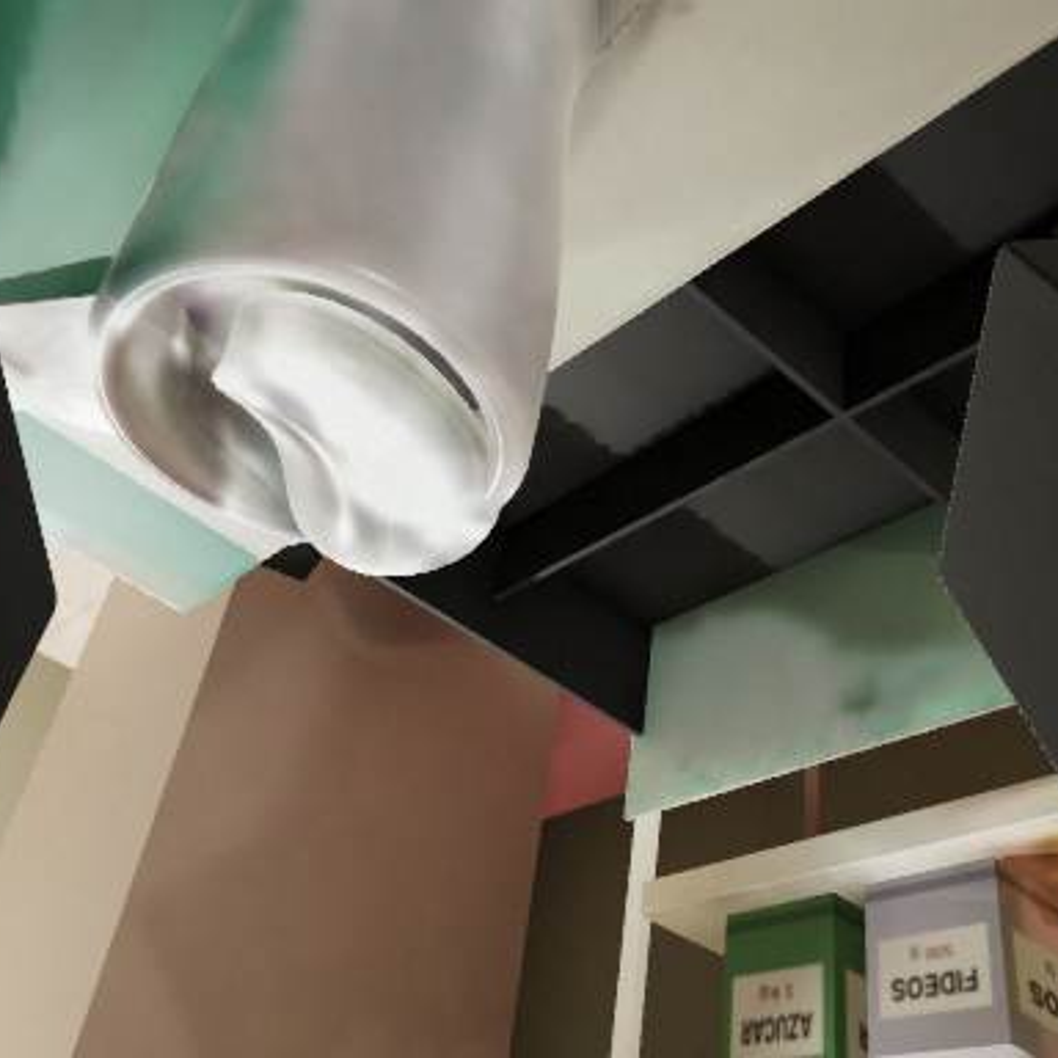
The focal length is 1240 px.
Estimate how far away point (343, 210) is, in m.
0.145
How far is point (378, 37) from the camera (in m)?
0.169
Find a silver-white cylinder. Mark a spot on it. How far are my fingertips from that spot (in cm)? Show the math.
Where the fingertips would meet: at (489, 435), depth ~ 7.6 cm
Silver-white cylinder: at (323, 205), depth ~ 14.5 cm
Ahead = object depth - fingertip depth = 14.5 - 7.6 = 6.9 cm
Right of the fingertips ~ -1.7 cm
Down from the fingertips ~ -3.2 cm
Total distance = sqrt(ahead**2 + right**2 + down**2) = sqrt(6.9**2 + (-1.7)**2 + (-3.2)**2) = 7.8 cm
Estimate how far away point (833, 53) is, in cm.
22.2
